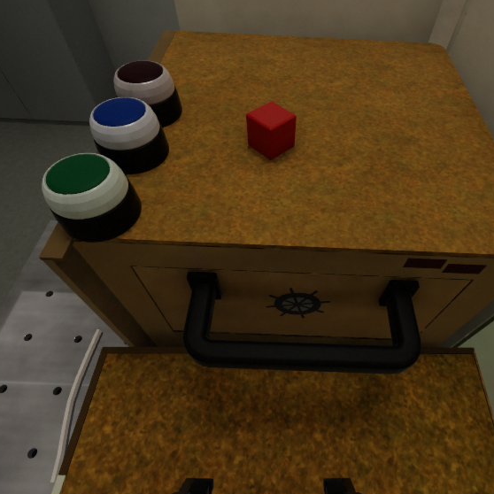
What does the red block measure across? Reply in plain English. To grasp the red block, the gripper must open about 5.6 centimeters.
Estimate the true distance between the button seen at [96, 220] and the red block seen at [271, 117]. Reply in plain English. The segment joining the button seen at [96, 220] and the red block seen at [271, 117] has a length of 18.2 centimeters.
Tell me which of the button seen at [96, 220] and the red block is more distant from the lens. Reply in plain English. Out of the button seen at [96, 220] and the red block, the one further from the camera is the red block.
